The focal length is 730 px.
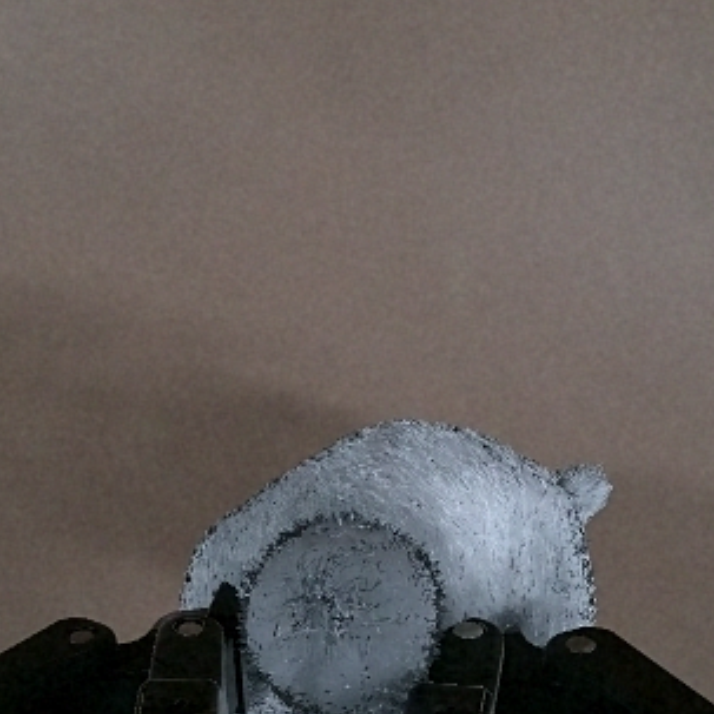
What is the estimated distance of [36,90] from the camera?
0.29 meters

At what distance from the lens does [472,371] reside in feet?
1.00

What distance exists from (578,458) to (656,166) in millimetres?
132

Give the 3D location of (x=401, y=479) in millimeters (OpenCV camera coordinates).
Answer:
(8, 23, 137)

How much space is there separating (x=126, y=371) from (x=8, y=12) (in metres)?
0.18

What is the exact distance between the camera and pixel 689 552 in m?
0.32

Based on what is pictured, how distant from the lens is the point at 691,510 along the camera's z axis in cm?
31.3

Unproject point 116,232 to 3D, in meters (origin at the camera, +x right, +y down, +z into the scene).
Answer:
(-0.104, -0.054, 0.302)

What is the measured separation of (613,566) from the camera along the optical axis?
318 millimetres

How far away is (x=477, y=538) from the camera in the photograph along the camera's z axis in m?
0.13

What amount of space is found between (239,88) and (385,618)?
251mm

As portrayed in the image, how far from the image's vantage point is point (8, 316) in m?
0.31

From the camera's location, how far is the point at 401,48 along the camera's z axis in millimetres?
286

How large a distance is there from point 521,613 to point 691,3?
28.1 cm

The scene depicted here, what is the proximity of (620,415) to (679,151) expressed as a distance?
0.391ft

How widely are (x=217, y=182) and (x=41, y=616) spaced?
231mm

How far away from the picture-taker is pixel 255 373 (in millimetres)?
309

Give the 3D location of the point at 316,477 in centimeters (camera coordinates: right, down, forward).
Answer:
(-0.8, 2.5, 14.8)
